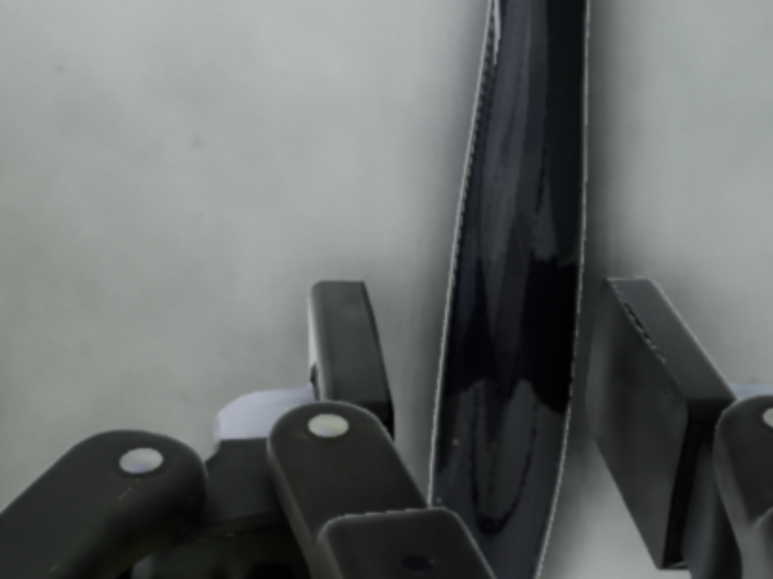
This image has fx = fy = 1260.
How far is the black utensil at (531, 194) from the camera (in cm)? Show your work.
Real span ≈ 1.6 cm
Endpoints: (462, 187), (585, 201)
Apparent span = √((585 - 462)² + (201 - 187)²) = 124 px
Distance = focal length × real span / apparent span = 1260 × 1.6 / 124 = 16.3 cm
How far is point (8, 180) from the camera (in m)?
0.185
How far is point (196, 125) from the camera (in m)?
0.180
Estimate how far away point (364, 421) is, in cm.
12.5
